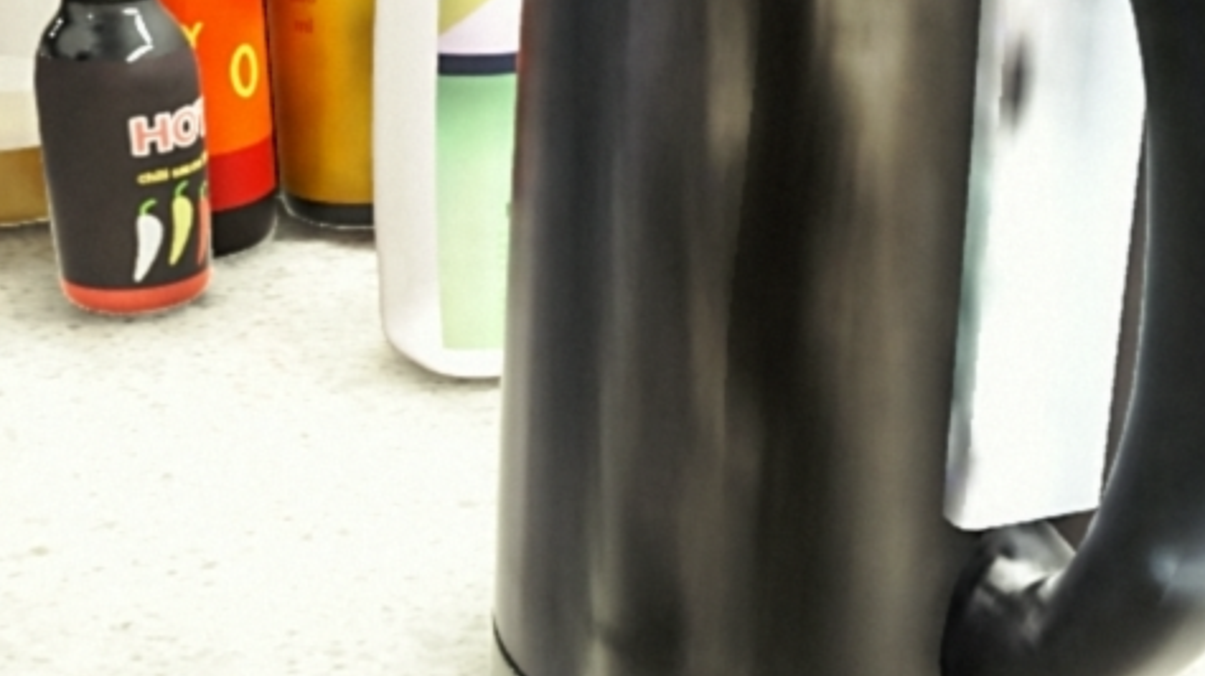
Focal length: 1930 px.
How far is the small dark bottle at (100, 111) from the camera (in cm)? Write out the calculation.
Real size ≈ 5.2 cm
Edge pixels: (35, 116), (203, 104)
Size in the image = √((203 - 35)² + (116 - 104)²) = 168 px
Distance = focal length · real size / size in the image = 1930 · 5.2 / 168 = 59.7 cm
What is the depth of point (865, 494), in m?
0.35
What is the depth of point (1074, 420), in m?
0.35
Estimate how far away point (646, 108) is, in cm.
33.9
